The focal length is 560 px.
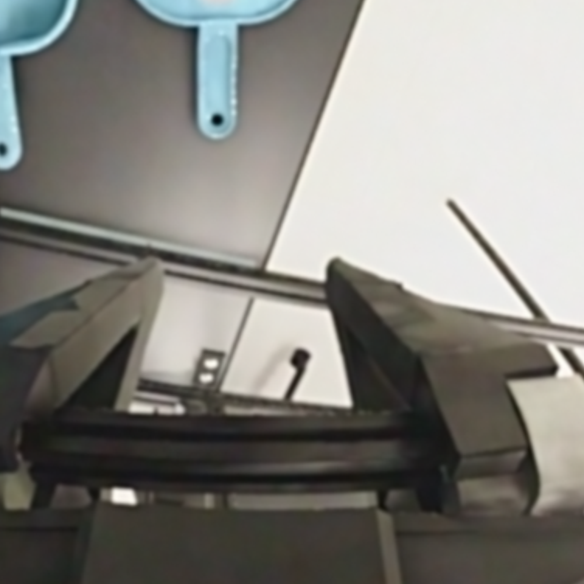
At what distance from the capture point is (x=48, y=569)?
0.05 metres

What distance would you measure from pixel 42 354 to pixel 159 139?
0.34 meters

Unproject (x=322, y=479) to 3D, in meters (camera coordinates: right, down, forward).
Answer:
(0.005, 0.030, 0.088)

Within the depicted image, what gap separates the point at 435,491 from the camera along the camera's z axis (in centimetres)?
9.2

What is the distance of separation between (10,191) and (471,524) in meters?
0.43

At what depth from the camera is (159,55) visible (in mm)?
361

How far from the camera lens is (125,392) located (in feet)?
0.42

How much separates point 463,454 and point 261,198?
1.262ft

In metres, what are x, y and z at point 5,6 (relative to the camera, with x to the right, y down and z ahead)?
(-0.199, -0.194, 0.317)

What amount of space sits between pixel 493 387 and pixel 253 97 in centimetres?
35.2

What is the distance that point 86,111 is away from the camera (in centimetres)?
37.6

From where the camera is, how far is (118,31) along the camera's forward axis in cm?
34.6

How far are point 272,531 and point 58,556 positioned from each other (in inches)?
1.02

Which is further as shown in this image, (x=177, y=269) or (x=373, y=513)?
(x=177, y=269)

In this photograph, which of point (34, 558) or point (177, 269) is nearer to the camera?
point (34, 558)

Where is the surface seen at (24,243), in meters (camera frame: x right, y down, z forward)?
(-0.216, -0.036, 0.415)

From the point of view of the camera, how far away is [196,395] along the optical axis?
55.3 cm

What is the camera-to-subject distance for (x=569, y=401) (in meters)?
0.08

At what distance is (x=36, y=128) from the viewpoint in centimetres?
37.6

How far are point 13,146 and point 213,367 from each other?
28.3 cm
